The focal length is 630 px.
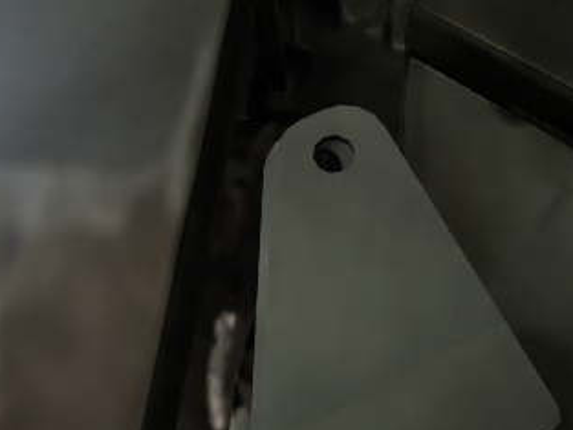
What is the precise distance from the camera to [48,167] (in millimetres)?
155

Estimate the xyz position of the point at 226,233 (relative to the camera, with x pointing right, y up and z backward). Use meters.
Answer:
(-0.086, -0.031, -1.010)

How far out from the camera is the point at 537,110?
0.219 meters

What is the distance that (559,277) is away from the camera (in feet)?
0.580

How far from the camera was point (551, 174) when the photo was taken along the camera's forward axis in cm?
18.8

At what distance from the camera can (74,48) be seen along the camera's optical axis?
0.548ft

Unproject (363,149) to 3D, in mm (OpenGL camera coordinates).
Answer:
(15, 12, -114)

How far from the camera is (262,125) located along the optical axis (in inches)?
42.09

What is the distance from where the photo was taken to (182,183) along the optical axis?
0.494 ft

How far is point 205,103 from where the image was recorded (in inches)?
6.23
